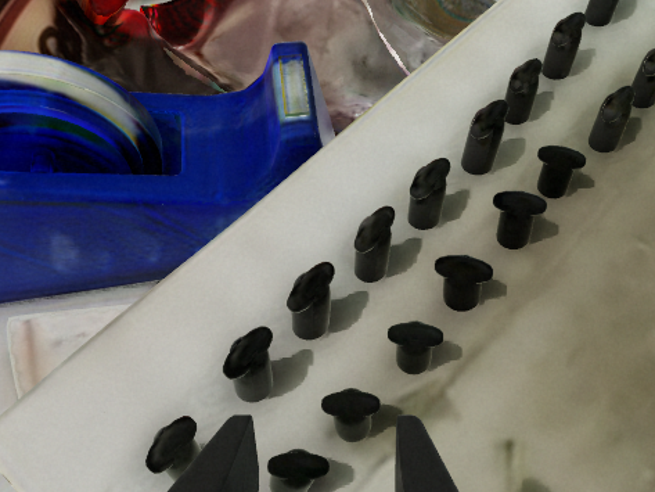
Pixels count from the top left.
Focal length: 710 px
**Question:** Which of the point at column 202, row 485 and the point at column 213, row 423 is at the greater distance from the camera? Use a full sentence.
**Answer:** Ranking the point at column 202, row 485 and the point at column 213, row 423 by depth, the farther comes out as the point at column 213, row 423.

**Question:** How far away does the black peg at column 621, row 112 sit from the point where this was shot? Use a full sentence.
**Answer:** The distance between the lens and the black peg at column 621, row 112 is 206 mm.

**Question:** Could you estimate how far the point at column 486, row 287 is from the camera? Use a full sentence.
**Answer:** The range from the camera to the point at column 486, row 287 is 198 mm.

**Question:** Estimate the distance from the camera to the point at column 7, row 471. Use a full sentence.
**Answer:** In camera coordinates, the point at column 7, row 471 has a depth of 180 mm.

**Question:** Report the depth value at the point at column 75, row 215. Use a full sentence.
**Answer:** The distance from the camera to the point at column 75, row 215 is 279 mm.

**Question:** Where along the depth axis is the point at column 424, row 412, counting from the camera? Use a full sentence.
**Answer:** The point at column 424, row 412 lies at roughly 180 mm from the camera.

